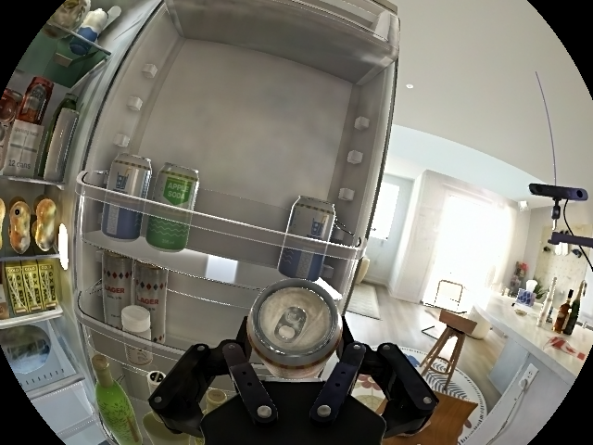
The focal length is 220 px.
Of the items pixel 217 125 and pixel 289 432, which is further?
pixel 217 125

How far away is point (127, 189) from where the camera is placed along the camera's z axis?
9.05 inches

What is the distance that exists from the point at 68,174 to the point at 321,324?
60.0 cm

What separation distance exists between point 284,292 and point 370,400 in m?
1.70

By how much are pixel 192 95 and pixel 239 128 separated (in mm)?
109

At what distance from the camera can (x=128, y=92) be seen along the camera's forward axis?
0.739ft

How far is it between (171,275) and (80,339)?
354 mm

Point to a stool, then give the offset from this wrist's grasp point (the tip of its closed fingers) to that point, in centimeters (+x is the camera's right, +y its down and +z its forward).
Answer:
(459, 331), offset (135.5, 82.4, 116.0)

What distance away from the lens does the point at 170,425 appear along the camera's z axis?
2.50 inches

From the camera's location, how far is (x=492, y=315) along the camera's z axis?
79.3 cm

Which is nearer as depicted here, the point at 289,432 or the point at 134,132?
the point at 289,432

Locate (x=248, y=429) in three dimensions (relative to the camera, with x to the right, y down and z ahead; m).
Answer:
(-0.020, 0.088, 0.063)

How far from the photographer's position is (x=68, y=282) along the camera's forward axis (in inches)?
11.92

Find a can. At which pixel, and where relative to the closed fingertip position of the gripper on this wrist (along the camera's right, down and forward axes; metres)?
(284,325), offset (-0.006, -0.018, -0.046)

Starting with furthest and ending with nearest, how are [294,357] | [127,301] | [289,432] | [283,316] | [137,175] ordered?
[127,301]
[137,175]
[283,316]
[294,357]
[289,432]

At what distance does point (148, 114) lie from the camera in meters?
0.29

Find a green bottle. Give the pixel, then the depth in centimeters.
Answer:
(119, 398), 18.5 centimeters

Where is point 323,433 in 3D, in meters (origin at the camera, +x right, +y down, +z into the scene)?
(0.011, 0.088, 0.062)

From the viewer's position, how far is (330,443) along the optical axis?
56 mm

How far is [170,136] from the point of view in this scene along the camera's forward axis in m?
0.30
